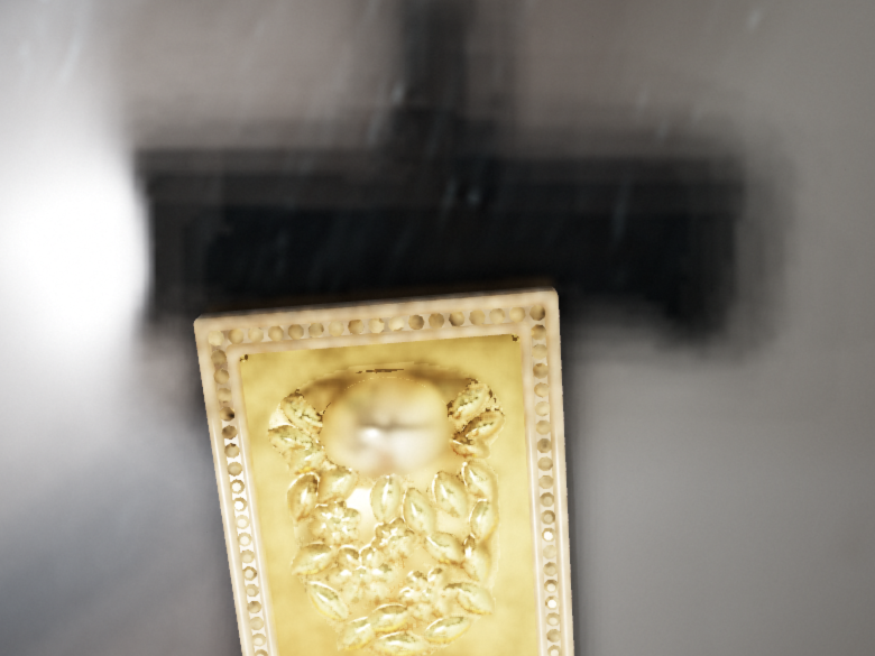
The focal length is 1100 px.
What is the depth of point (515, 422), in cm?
11.8
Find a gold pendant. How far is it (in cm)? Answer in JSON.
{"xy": [372, 471], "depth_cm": 11.8}
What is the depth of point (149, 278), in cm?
11.7
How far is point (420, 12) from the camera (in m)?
0.109
